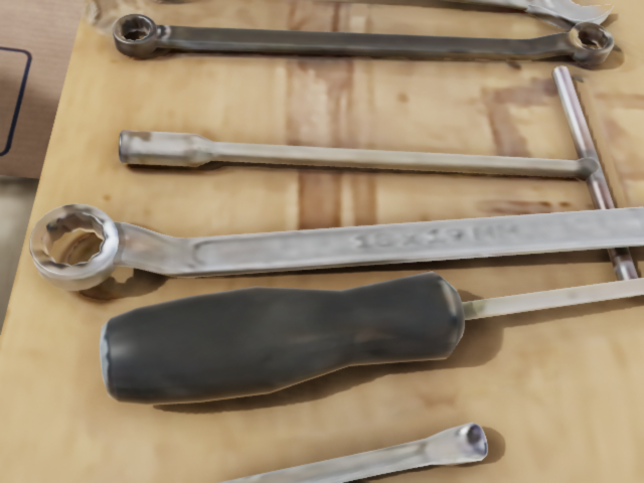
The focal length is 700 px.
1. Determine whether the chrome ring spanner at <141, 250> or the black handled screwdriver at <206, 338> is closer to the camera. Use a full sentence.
Between the black handled screwdriver at <206, 338> and the chrome ring spanner at <141, 250>, the nearer to the camera turns out to be the black handled screwdriver.
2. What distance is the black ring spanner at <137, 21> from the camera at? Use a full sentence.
The depth of the black ring spanner at <137, 21> is 30.7 cm.
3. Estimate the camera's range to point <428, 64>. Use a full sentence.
Seen from the camera, point <428, 64> lies at a depth of 32.8 cm.
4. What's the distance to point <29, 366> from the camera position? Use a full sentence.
The photo places point <29, 366> at a depth of 23.3 cm.
